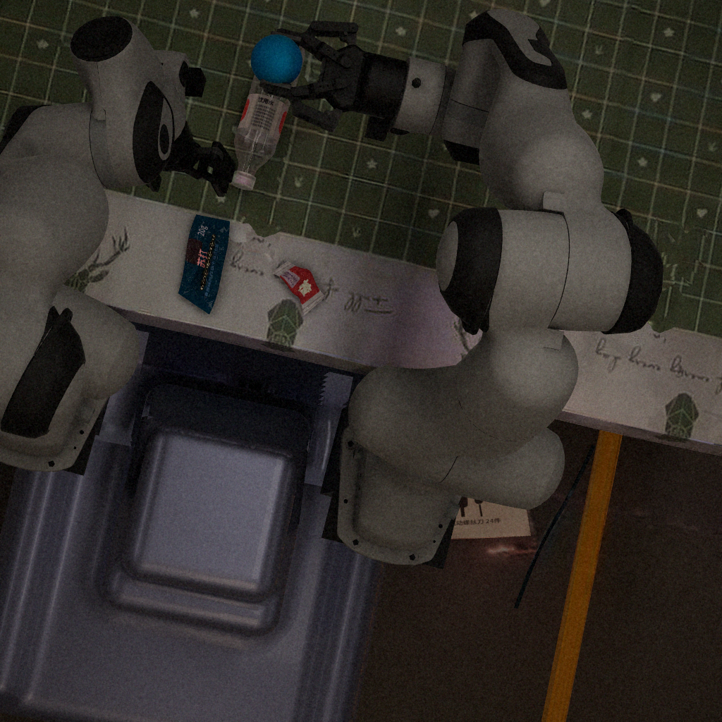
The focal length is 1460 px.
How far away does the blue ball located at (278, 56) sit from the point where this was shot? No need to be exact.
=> The depth is 1.8 metres.
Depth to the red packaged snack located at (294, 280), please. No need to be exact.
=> Around 2.0 metres.
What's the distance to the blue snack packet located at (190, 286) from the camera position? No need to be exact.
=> The camera is 2.0 metres from the blue snack packet located at (190, 286).
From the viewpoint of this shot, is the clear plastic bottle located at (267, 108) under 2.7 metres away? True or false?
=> true
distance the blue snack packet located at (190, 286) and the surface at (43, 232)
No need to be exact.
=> Around 0.7 metres.
